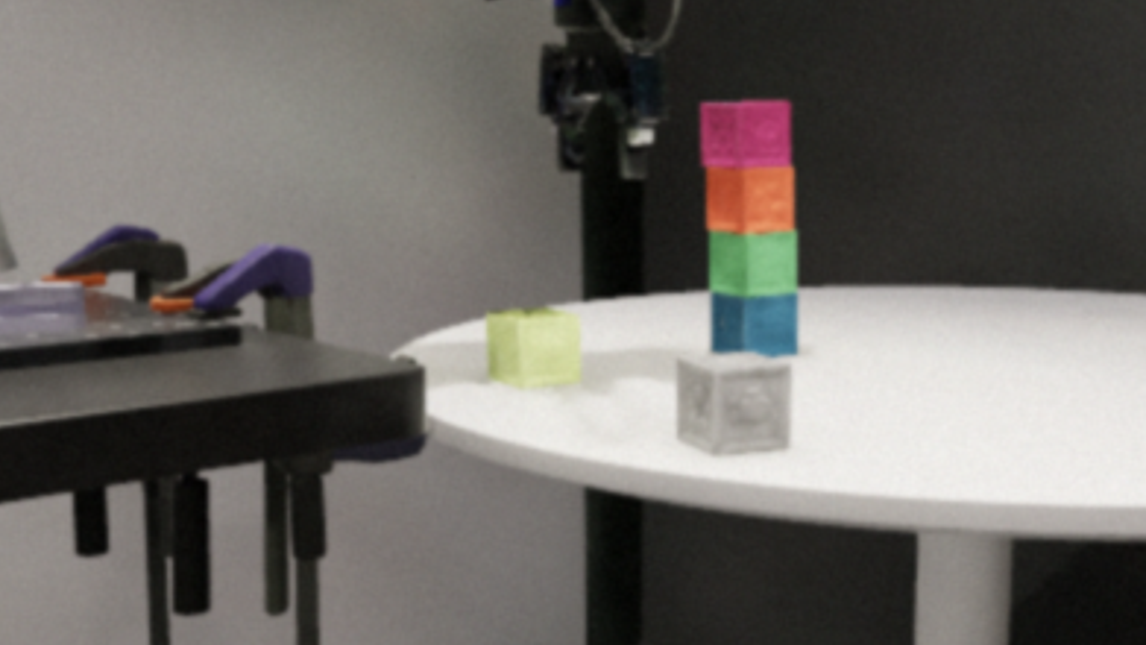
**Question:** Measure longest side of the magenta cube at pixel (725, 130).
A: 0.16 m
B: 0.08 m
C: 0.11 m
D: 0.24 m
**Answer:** B

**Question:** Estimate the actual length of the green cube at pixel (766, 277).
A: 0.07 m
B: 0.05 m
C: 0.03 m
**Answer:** A

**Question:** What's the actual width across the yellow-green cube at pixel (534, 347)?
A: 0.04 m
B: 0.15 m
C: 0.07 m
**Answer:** C

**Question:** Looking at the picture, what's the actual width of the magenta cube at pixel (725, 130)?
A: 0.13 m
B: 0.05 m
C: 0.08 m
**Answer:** B

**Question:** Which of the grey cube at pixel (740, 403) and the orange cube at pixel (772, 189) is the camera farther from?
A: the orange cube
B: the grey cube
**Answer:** A

